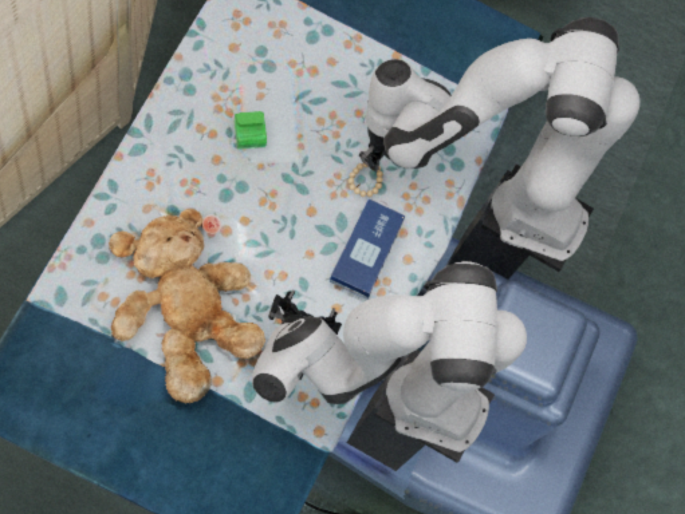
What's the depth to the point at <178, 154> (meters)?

3.05

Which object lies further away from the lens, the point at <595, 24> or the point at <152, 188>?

point at <152, 188>

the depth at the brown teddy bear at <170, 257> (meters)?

2.87

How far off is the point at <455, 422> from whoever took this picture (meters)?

2.85

